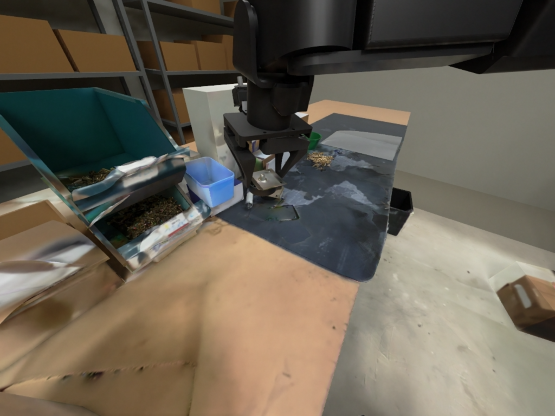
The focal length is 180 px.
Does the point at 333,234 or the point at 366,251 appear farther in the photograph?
the point at 333,234

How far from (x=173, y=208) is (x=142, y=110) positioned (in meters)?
0.15

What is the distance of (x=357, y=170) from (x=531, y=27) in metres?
0.51

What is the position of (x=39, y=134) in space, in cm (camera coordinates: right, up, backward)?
(-36.0, 11.2, -27.7)

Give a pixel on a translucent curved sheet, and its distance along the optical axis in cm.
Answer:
(388, 151), 68.8 cm

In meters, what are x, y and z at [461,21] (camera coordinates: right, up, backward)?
(0.121, 0.122, -0.120)

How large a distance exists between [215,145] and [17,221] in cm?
36.1

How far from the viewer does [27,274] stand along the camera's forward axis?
7.54 inches

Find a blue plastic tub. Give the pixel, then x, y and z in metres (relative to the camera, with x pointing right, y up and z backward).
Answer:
(205,180), at (-0.165, 0.062, -0.415)

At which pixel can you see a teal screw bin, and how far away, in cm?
[110, 233], 35.4 cm

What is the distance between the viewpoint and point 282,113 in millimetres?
199

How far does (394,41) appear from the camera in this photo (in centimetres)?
12.3

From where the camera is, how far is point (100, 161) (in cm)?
34.1

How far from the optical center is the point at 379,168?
0.63 meters

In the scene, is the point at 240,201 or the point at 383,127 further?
the point at 383,127

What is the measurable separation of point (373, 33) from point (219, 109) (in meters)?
0.35

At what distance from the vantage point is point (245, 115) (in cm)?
23.8

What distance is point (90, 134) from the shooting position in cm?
32.2

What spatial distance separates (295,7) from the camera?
117mm

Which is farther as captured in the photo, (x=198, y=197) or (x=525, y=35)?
(x=198, y=197)
